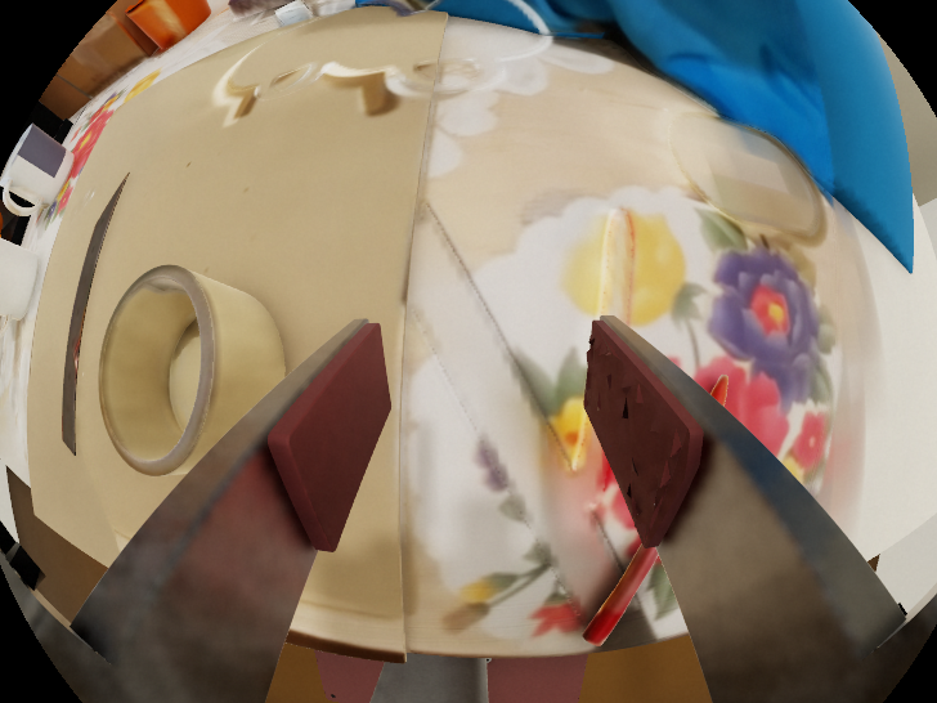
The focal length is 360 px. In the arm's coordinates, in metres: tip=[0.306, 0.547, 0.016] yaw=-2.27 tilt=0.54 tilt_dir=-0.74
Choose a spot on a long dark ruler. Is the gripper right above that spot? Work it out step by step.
Long dark ruler: at (84, 294)
Where the gripper would land: (480, 386)
Error right in the picture ≈ -0.315 m
Error up in the picture ≈ 0.071 m
Picture right, in the arm's axes = (cos(yaw), sin(yaw)) = (cos(-2.27), sin(-2.27)) = (-0.644, -0.765)
Picture up, in the arm's axes = (-sin(yaw), cos(yaw)) = (0.765, -0.644)
Move = error right × picture right + error up × picture up = -0.315 × (-0.644, -0.765) + 0.071 × (0.765, -0.644) = (0.257, 0.195) m
Target = tip + move = (0.306, 0.547) + (0.257, 0.195) = (0.563, 0.742) m
Distance to move = √(0.257² + 0.195²) = 0.323 m
Lined up (within 0.02 m)? 0.323 ≥ 0.02, so no
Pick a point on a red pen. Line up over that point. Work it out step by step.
Red pen: at (632, 583)
Where the gripper would land: (480, 386)
Error right in the picture ≈ 0.070 m
Error up in the picture ≈ -0.095 m
Picture right, in the arm's axes = (cos(yaw), sin(yaw)) = (cos(-2.27), sin(-2.27)) = (-0.644, -0.765)
Picture up, in the arm's axes = (-sin(yaw), cos(yaw)) = (0.765, -0.644)
Move = error right × picture right + error up × picture up = 0.070 × (-0.644, -0.765) + (-0.095) × (0.765, -0.644) = (-0.118, 0.008) m
Target = tip + move = (0.306, 0.547) + (-0.118, 0.008) = (0.188, 0.555) m
Distance to move = √((-0.118)² + 0.008²) = 0.118 m
Already lined up (within 0.02 m)? 0.118 ≥ 0.02, so no
